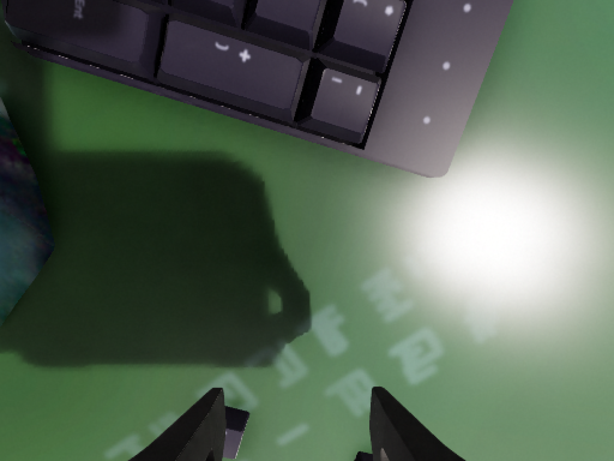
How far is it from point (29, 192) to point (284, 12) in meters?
0.096

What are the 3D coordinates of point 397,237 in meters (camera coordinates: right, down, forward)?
(0.030, 0.002, 0.136)

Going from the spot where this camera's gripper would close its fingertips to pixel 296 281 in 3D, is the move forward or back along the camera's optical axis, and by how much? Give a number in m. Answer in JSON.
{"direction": "forward", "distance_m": 0.030}

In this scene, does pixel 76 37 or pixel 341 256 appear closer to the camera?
pixel 76 37

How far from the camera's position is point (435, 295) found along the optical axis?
141 mm

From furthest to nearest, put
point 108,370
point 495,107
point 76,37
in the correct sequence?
point 108,370 > point 495,107 > point 76,37

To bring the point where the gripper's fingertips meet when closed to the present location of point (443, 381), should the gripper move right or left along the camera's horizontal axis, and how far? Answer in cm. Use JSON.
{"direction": "right", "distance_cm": 5.3}

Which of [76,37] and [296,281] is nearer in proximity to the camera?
[76,37]

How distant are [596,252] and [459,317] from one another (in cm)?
5.0

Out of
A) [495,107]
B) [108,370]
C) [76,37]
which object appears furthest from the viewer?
[108,370]

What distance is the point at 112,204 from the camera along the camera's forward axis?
132 millimetres

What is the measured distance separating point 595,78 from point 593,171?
1.12 inches

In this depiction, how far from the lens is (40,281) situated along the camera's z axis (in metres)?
0.139

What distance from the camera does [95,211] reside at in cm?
13.3

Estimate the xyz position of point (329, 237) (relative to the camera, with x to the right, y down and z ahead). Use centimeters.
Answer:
(0.7, 0.2, 13.5)

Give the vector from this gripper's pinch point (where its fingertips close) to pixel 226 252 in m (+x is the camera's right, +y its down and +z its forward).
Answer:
(-0.025, -0.040, 0.027)

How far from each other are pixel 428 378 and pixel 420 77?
0.106 meters

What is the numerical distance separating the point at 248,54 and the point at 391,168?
2.21 inches

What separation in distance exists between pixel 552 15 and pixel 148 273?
0.149m

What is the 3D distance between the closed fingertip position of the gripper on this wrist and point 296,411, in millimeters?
48

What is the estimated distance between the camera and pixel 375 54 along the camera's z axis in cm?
9.9

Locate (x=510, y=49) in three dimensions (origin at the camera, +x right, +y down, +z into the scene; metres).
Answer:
(0.061, -0.054, 0.121)

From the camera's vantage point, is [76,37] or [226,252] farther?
[226,252]

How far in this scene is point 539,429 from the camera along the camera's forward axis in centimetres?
15.6

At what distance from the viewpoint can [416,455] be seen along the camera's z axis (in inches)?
2.78

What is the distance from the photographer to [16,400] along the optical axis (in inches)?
5.93

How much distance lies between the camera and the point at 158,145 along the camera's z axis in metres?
0.127
